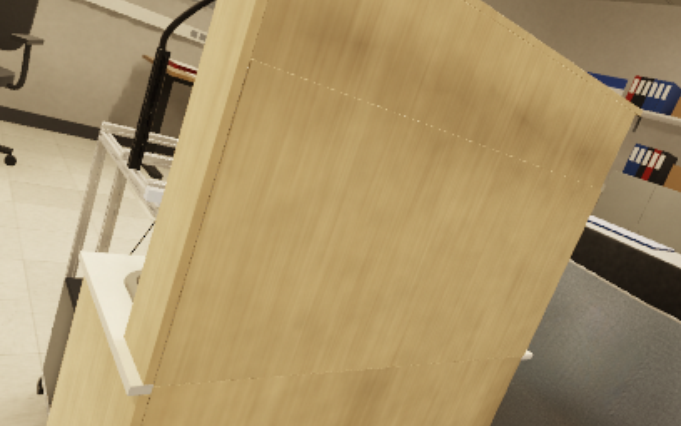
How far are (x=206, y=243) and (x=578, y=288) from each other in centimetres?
79.3

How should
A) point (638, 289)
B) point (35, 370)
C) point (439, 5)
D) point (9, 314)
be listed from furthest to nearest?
point (9, 314) > point (35, 370) > point (638, 289) > point (439, 5)

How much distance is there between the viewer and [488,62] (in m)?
0.542

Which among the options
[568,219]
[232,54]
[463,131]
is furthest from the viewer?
[568,219]

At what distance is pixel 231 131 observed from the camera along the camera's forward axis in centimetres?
41.6

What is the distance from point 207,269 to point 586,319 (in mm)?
780

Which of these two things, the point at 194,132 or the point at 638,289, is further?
the point at 638,289

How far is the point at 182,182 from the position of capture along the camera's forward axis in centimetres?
45.7

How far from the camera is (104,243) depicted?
1083 millimetres

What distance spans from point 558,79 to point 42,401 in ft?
4.621

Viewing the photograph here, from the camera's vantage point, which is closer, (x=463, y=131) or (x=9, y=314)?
(x=463, y=131)

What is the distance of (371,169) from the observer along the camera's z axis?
1.666ft

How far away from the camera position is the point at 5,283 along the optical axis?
70.76 inches

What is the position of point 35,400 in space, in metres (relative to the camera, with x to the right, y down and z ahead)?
(-0.767, 0.473, 1.340)

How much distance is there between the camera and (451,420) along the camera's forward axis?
0.783m

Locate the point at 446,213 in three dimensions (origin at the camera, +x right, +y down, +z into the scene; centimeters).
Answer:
(12.5, 0.0, 59.3)

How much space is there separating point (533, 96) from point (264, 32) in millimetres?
352

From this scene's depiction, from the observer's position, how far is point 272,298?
19.80 inches

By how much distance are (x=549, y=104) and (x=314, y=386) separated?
44.6cm

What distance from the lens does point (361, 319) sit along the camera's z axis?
1.914 ft

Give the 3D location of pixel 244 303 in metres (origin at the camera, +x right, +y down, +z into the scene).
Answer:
(-0.089, 0.085, 0.487)

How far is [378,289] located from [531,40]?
0.330 meters

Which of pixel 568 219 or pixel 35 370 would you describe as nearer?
pixel 568 219
